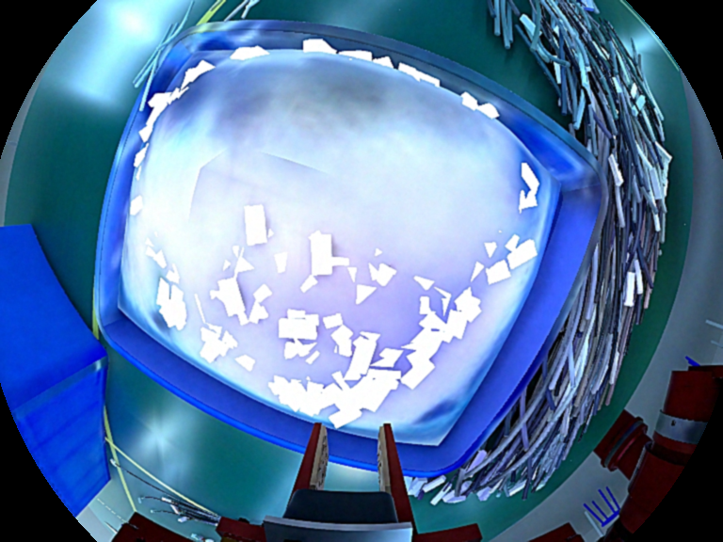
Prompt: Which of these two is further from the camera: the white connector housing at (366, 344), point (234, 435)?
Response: Point (234, 435) is the farther one.

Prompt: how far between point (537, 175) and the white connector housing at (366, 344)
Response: I'd say 14.9 cm.

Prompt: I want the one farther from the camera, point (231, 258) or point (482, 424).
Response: Point (482, 424) is the more distant one.

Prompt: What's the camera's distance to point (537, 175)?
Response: It's roughly 13.4 cm from the lens.

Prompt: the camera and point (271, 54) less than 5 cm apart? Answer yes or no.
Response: no

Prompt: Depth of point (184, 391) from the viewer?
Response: 15.0 cm.

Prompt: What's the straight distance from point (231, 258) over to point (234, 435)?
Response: I get 18.5 cm.

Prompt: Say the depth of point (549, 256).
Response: 16.0 cm, roughly.

